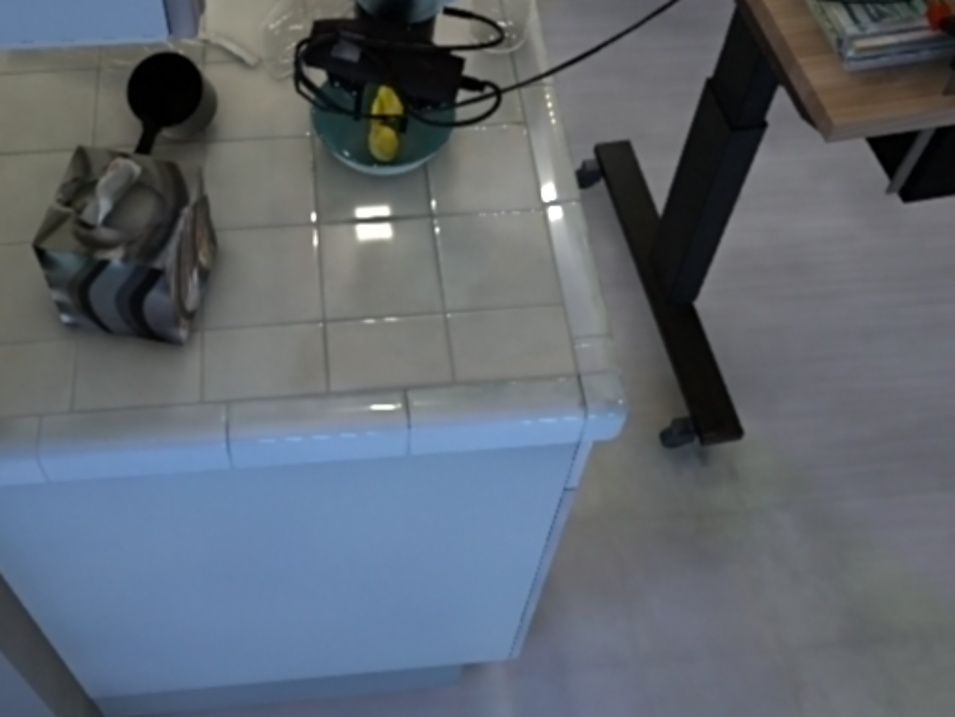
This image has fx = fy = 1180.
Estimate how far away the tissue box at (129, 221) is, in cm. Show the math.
Actual size ≈ 16.6 cm
Edges: (109, 332), (141, 155)
Size in the image = √((141 − 109)² + (332 − 155)²) = 180 px
Depth = focal length × actual size / size in the image = 1180 × 16.6 / 180 = 108.8 cm
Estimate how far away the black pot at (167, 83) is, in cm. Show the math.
Actual size ≈ 8.7 cm
Edges: (129, 107), (217, 97)
Size in the image = √((217 − 129)² + (107 − 97)²) = 89 px
Depth = focal length × actual size / size in the image = 1180 × 8.7 / 89 = 115.3 cm
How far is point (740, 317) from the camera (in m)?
2.17
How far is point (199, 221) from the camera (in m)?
1.05
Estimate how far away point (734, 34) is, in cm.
165.1
